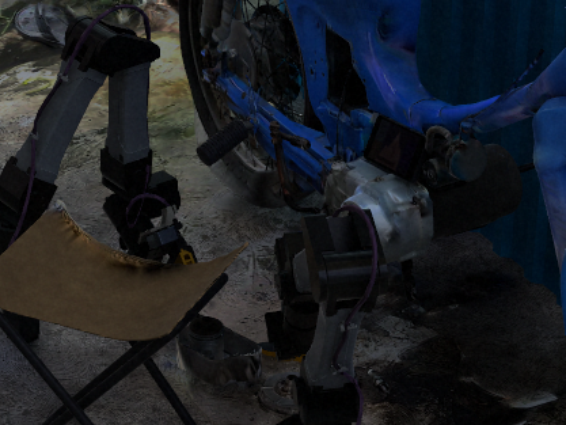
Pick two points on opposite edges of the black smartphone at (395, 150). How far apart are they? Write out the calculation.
Actual span ≈ 7.4 cm
Endpoints: (386, 169), (407, 126)
Apparent span = √((407 − 386)² + (169 − 126)²) = 48 px
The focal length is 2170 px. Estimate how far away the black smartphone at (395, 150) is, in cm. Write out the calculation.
Distance from the camera = focal length × actual span ÷ apparent span = 2170 × 7.4 ÷ 48 = 334.5 cm
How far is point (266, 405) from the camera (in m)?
3.442
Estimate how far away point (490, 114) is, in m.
3.095
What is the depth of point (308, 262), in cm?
283.1
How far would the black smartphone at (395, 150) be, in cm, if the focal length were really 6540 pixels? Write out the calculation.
Distance from the camera = focal length × actual span ÷ apparent span = 6540 × 7.4 ÷ 48 = 1008.2 cm
